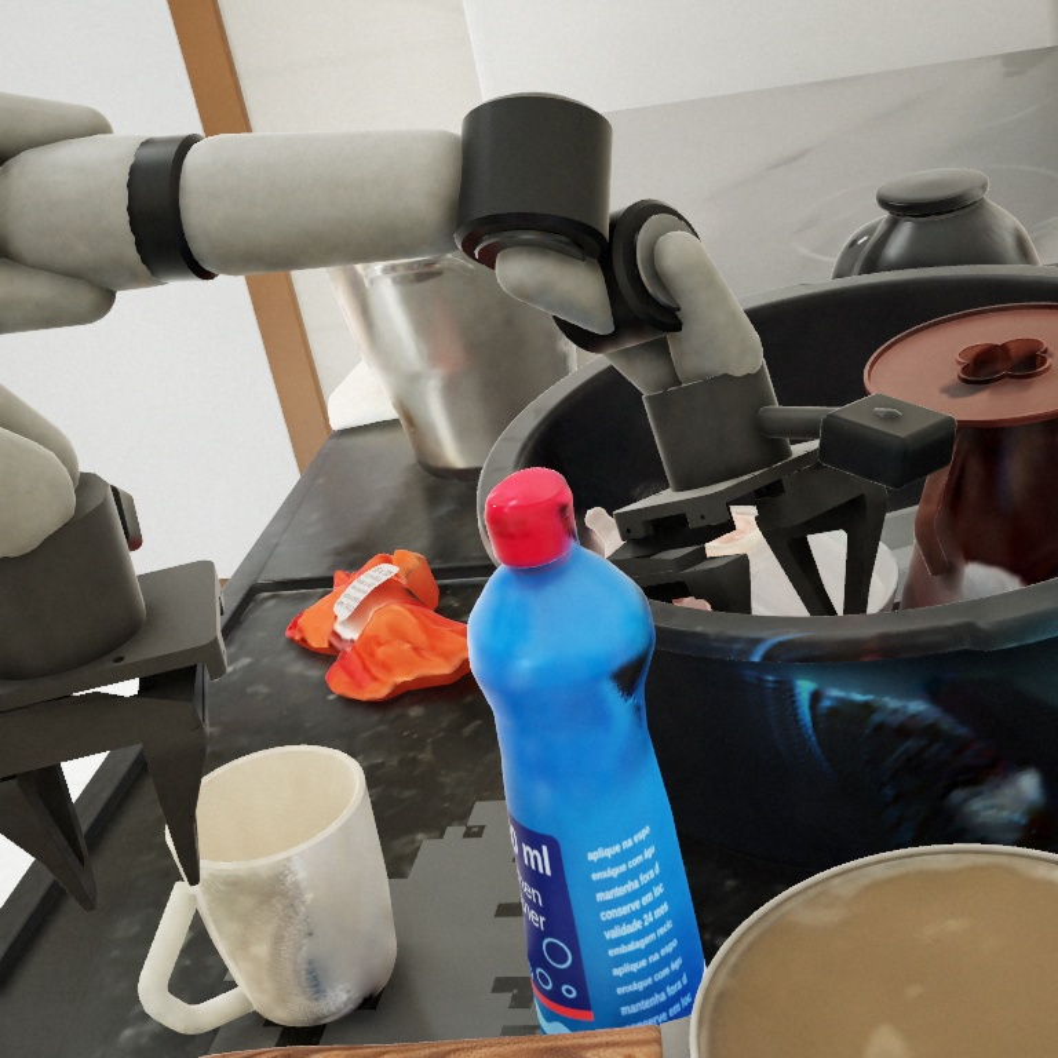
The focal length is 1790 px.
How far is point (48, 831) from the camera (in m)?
0.58
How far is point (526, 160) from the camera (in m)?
0.72
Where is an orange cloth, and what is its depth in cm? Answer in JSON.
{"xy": [354, 619], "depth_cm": 105.3}
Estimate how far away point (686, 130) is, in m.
1.69
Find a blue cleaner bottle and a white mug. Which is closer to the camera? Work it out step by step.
Blue cleaner bottle: at (588, 699), depth ≈ 61.0 cm
White mug: at (292, 920), depth ≈ 73.2 cm
Comparison: 61.0 < 73.2
Closer: blue cleaner bottle
